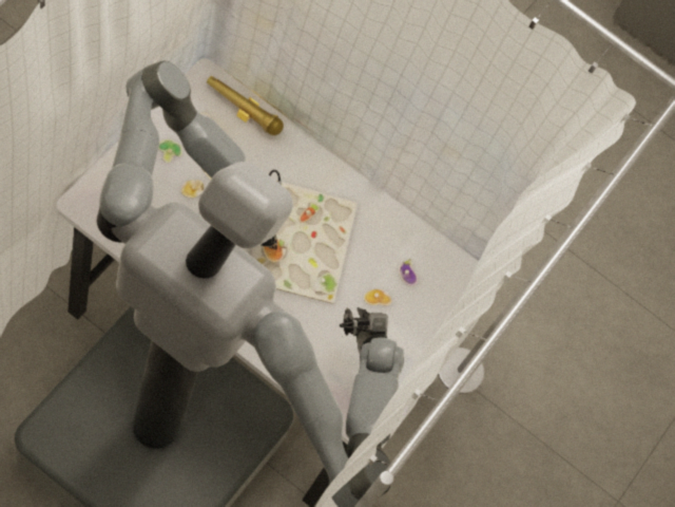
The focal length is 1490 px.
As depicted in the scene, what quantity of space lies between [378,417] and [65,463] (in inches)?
45.96

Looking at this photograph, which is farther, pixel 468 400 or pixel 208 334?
pixel 468 400

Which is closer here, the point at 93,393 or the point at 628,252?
the point at 93,393

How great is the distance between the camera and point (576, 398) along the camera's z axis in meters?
4.633

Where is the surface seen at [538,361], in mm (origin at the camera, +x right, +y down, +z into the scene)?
(629, 338, 4659)

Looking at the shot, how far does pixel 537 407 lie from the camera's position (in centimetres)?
459.6

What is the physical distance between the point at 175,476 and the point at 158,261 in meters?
1.137

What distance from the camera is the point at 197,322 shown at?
10.006 ft

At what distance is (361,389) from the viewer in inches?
127.45

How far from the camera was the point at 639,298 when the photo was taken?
481.9 centimetres

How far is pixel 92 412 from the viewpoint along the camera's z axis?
13.315 feet

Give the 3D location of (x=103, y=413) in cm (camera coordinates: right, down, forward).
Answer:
(-63.7, 43.6, 406.3)

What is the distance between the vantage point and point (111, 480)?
13.102 feet

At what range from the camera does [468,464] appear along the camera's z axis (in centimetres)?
447.9

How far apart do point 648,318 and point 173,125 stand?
2036 mm

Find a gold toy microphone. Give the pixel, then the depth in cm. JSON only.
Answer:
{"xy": [275, 127], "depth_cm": 390.3}

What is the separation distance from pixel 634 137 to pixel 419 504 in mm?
1522

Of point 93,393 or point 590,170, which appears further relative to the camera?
point 590,170
